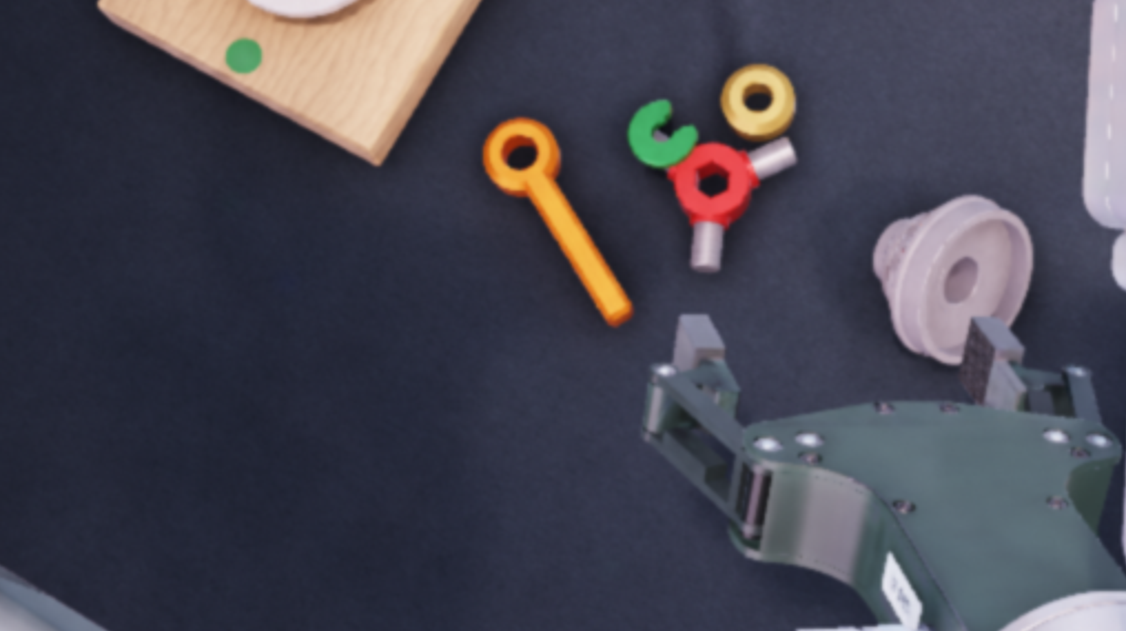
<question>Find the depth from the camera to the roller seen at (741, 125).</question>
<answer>692 mm.</answer>
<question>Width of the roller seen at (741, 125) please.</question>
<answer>25 mm.</answer>
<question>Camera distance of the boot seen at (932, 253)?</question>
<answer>643 mm.</answer>
